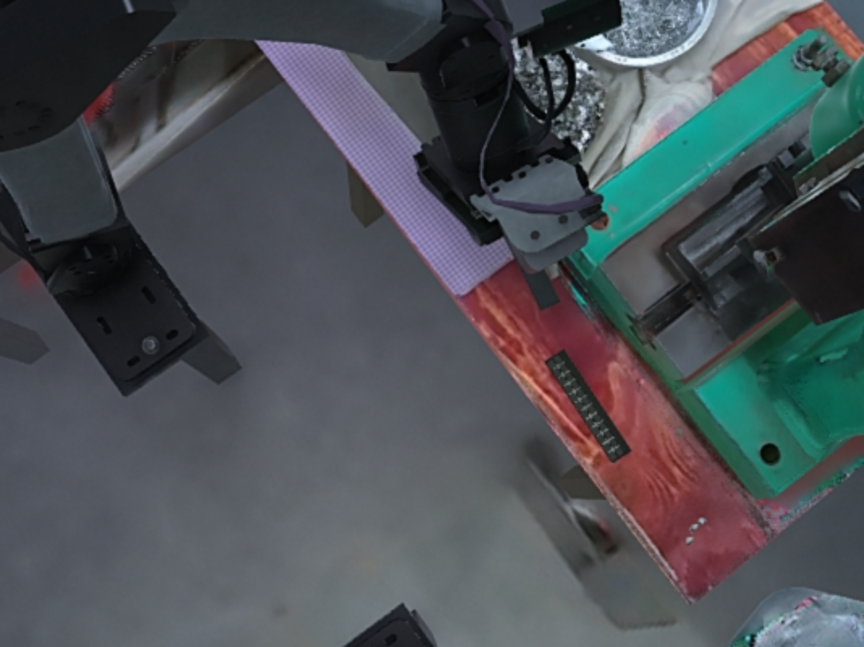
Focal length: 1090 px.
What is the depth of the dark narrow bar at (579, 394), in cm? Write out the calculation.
Physical size ≈ 9.3 cm
Opposite edges: (554, 356), (622, 457)
Size in pixels = √((622 − 554)² + (457 − 356)²) = 122 px
Distance = focal length × physical size ÷ size in pixels = 1090 × 9.3 ÷ 122 = 83.1 cm
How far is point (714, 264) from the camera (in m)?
0.758
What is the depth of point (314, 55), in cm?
86.1
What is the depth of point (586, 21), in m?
0.656
